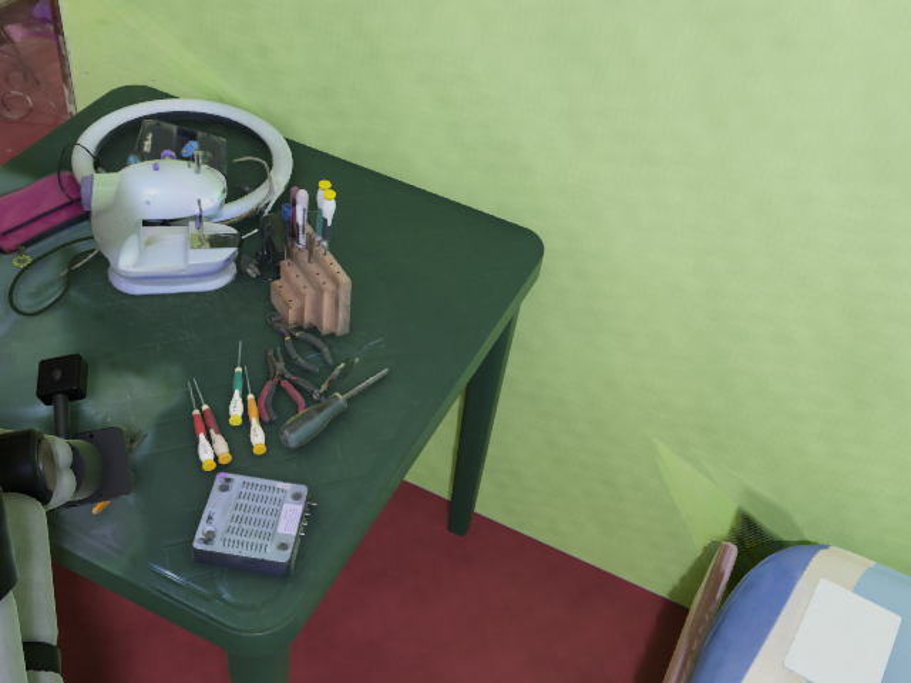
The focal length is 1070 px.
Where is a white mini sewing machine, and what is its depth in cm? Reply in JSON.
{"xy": [133, 253], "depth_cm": 129.1}
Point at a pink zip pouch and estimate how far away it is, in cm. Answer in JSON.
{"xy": [54, 211], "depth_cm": 140.3}
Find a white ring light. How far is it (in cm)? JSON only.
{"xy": [87, 140], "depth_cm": 149.2}
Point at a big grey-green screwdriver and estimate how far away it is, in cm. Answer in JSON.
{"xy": [318, 419], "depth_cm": 118.6}
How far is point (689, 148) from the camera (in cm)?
132.0
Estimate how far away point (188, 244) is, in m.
1.33
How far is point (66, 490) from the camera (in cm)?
95.1
